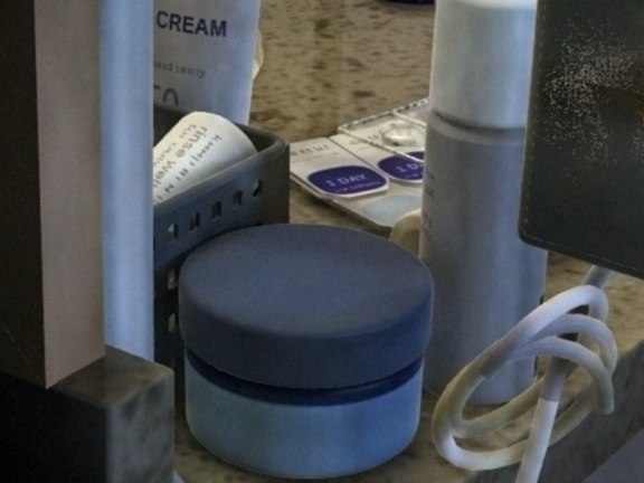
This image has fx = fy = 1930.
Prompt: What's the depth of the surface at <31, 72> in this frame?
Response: I'd estimate 362 millimeters.

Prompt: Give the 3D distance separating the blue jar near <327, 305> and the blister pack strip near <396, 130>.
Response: Just about 223 millimeters.

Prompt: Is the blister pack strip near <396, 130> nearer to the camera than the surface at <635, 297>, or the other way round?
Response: It looks like the surface at <635, 297> is nearer.

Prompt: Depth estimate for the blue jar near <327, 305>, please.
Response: Close to 504 millimeters.

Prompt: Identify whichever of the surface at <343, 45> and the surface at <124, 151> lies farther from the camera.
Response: That's the surface at <343, 45>.

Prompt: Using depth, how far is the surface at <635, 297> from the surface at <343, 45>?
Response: Around 259 millimeters, point to point.

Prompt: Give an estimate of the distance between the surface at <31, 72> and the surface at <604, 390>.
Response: They're about 125 millimeters apart.

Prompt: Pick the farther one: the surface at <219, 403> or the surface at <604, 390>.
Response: The more distant is the surface at <219, 403>.

